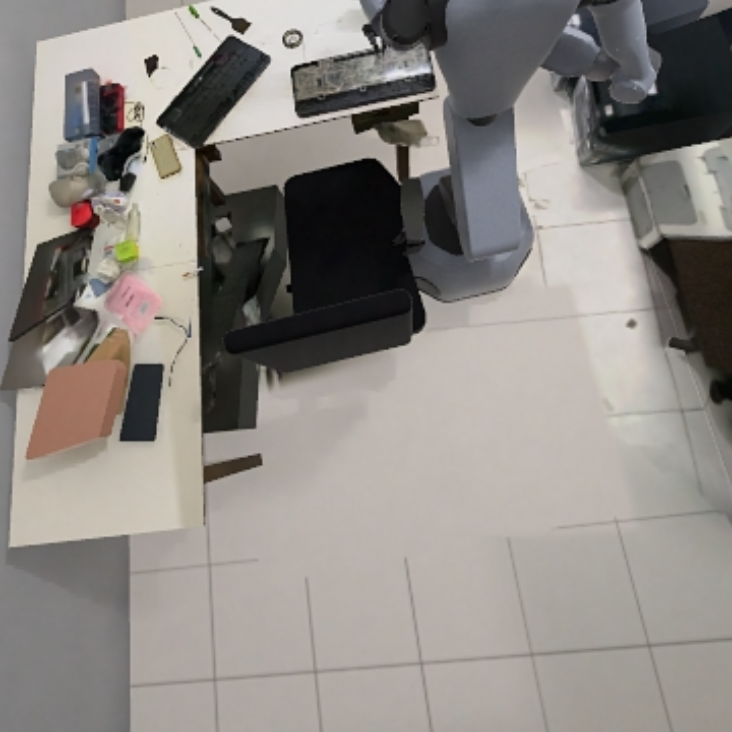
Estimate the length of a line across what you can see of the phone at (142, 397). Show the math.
Actual size ≈ 21.7 cm
Edge pixels: (137, 440), (147, 364)
Size in the image = √((147 - 137)² + (440 - 364)²) = 77 px
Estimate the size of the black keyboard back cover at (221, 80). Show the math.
Actual size ≈ 42.1 cm
Edge pixels: (175, 137), (251, 45)
Size in the image = √((251 - 175)² + (137 - 45)²) = 119 px
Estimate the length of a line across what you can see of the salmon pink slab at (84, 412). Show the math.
Actual size ≈ 21.1 cm
Edge pixels: (41, 401), (113, 420)
Size in the image = √((113 - 41)² + (420 - 401)²) = 74 px
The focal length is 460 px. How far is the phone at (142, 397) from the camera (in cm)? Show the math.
Distance = focal length × actual size / size in the image = 460 × 21.7 / 77 = 129.6 cm
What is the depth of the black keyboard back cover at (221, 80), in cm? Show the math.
Distance = focal length × actual size / size in the image = 460 × 42.1 / 119 = 162.7 cm
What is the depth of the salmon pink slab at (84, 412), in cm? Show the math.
Distance = focal length × actual size / size in the image = 460 × 21.1 / 74 = 131.2 cm
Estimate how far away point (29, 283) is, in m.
1.448
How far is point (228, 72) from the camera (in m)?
1.564
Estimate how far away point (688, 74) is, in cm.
183.0
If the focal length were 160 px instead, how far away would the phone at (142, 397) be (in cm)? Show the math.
Distance = focal length × actual size / size in the image = 160 × 21.7 / 77 = 45.1 cm
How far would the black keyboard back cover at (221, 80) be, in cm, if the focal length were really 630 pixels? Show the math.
Distance = focal length × actual size / size in the image = 630 × 42.1 / 119 = 222.9 cm
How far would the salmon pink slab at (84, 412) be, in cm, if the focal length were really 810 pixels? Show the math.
Distance = focal length × actual size / size in the image = 810 × 21.1 / 74 = 231.0 cm
